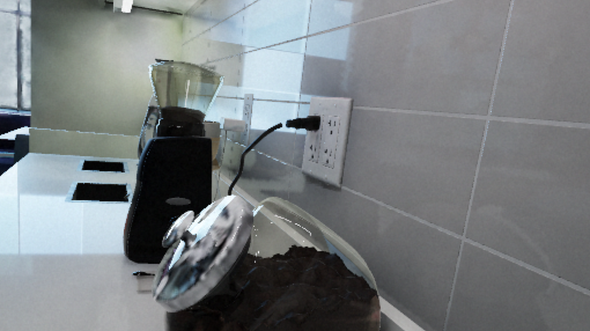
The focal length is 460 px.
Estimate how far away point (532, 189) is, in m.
0.33
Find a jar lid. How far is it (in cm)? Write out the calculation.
Pixel: (204, 245)
Edge pixels: (153, 300), (242, 199)
Apparent span = sqrt((242 - 153)^2 + (300 - 199)^2) = 135 px
True span: about 12.7 cm
Distance = focal length * true span / apparent span = 460 * 12.7 / 135 = 43.3 cm
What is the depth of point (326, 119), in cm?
63.7
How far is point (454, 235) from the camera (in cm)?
40.8
